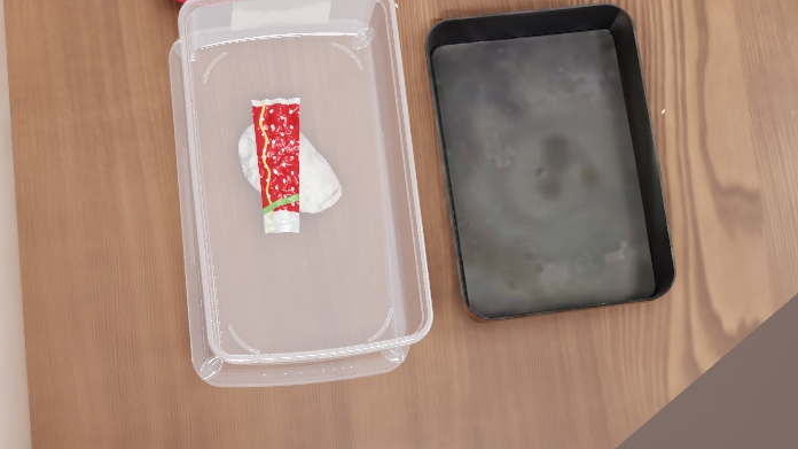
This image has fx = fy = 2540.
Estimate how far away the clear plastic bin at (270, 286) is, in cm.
214.1
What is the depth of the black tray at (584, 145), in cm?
224.9
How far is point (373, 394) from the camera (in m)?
2.189
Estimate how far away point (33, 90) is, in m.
2.244
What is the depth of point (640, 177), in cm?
225.6
